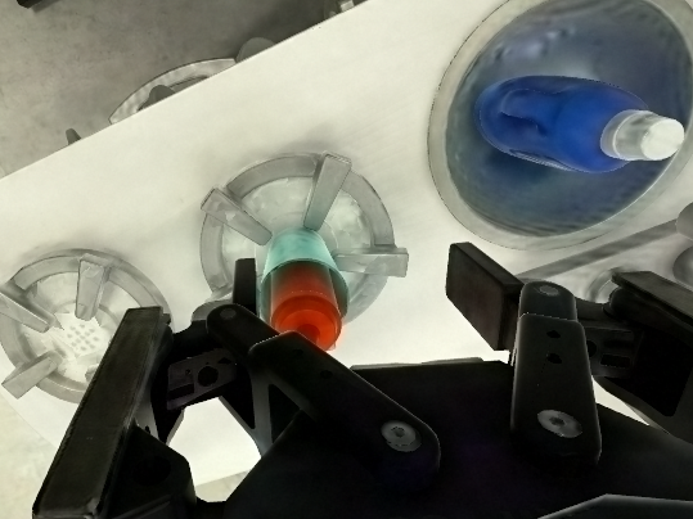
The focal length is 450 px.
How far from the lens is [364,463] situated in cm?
7.5

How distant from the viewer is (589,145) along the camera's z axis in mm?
265

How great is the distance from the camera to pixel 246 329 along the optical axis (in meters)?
0.108

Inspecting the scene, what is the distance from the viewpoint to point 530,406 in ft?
0.274

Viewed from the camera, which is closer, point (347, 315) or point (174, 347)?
point (174, 347)

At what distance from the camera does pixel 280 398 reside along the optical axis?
0.098 metres

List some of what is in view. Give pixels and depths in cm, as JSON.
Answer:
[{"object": "blue bottle", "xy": [529, 132], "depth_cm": 29.6}]

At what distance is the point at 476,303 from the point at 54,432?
36.9cm

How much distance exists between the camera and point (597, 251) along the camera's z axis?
33.9 centimetres

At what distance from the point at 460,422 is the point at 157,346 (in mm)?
65

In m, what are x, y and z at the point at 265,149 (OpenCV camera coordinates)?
(-0.055, -0.070, 0.281)

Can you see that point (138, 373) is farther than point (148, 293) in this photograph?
No

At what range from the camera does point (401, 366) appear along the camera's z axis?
0.333 feet

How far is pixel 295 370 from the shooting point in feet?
0.288

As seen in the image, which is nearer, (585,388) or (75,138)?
(585,388)

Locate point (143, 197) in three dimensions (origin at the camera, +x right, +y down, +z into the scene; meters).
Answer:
(-0.139, -0.042, 0.279)

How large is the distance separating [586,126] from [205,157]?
0.700 ft

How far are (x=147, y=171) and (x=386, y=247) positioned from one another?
0.540 feet
